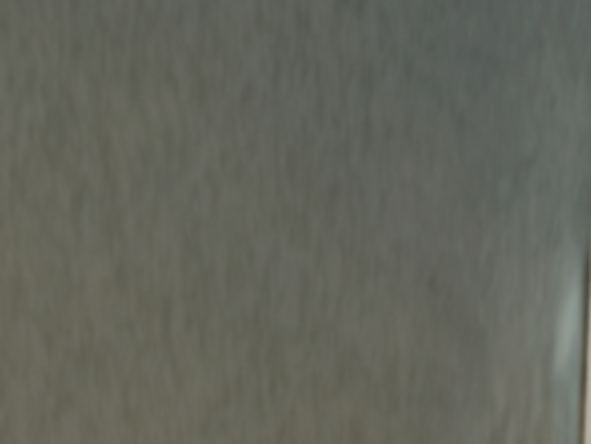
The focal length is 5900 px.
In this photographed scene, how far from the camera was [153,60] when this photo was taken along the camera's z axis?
1.862 meters

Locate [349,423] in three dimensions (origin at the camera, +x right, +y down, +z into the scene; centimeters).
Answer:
(2.0, 7.4, 215.1)

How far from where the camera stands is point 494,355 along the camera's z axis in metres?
2.214

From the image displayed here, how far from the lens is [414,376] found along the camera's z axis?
2169mm

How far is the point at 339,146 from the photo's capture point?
6.569ft

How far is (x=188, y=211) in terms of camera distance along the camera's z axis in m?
1.946

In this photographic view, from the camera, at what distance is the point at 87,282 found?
192.2cm

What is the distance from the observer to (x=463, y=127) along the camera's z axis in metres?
2.069

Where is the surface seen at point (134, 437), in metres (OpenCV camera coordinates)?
(-0.055, 0.074, 2.021)

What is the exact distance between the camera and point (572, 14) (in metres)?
2.079

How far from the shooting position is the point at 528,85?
2.088 meters

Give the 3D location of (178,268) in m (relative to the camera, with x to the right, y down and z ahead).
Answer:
(-0.039, 0.016, 1.967)
